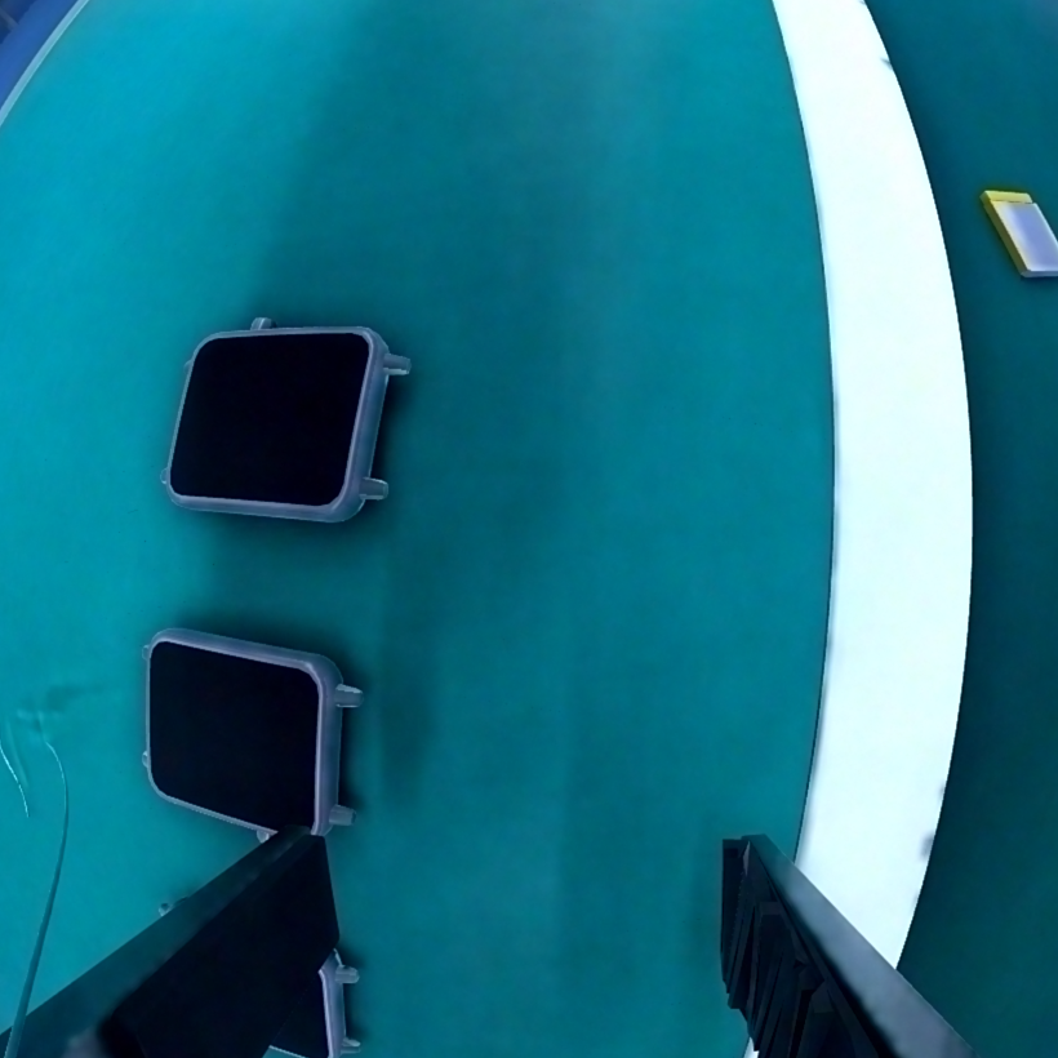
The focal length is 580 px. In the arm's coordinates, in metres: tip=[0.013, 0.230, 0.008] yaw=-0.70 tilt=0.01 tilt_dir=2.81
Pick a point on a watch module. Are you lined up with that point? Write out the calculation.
Watch module: at (231, 727)
Going straight down, the gripper lands at: (536, 815)
Gap right in the image ≈ -0.062 m
Gap up in the image ≈ 0.019 m
Image right, in the arm's axes = (cos(yaw), sin(yaw)) = (cos(-0.70), sin(-0.70)) = (0.765, -0.644)
Image up, in the arm's axes = (-sin(yaw), cos(yaw)) = (0.644, 0.765)
Move = gap right × image right + gap up × image up = -0.062 × (0.765, -0.644) + 0.019 × (0.644, 0.765) = (-0.035, 0.054) m
New position = tip + move = (0.013, 0.230) + (-0.035, 0.054) = (-0.022, 0.284) m
Length of the move = √((-0.035)² + 0.054²) = 0.064 m
Lined up (within 0.02 m)? 0.064 ≥ 0.02, so no
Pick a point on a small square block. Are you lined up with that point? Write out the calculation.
Small square block: at (1035, 250)
Going straight down, the gripper lands at: (536, 815)
Gap right in the image ≈ 0.138 m
Gap up in the image ≈ 0.144 m
Image right, in the arm's axes = (cos(yaw), sin(yaw)) = (cos(-0.70), sin(-0.70)) = (0.765, -0.644)
Image up, in the arm's axes = (-sin(yaw), cos(yaw)) = (0.644, 0.765)
Move = gap right × image right + gap up × image up = 0.138 × (0.765, -0.644) + 0.144 × (0.644, 0.765) = (0.198, 0.021) m
New position = tip + move = (0.013, 0.230) + (0.198, 0.021) = (0.211, 0.251) m
Length of the move = √(0.198² + 0.021²) = 0.199 m
Lined up (within 0.02 m)? 0.199 ≥ 0.02, so no
